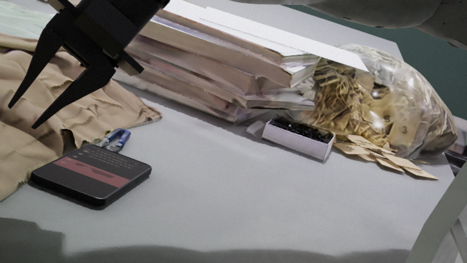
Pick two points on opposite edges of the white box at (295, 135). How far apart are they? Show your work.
Physical size ≈ 10.6 cm
Edge pixels: (265, 125), (331, 147)
Apparent size = √((331 - 265)² + (147 - 125)²) = 70 px
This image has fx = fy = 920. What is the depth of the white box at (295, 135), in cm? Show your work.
Depth = focal length × physical size / apparent size = 920 × 10.6 / 70 = 139.3 cm
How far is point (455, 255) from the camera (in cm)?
18.2
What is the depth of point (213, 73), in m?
1.411
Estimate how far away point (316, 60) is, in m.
1.561
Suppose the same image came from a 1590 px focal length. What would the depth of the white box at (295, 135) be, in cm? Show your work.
Depth = focal length × physical size / apparent size = 1590 × 10.6 / 70 = 240.8 cm
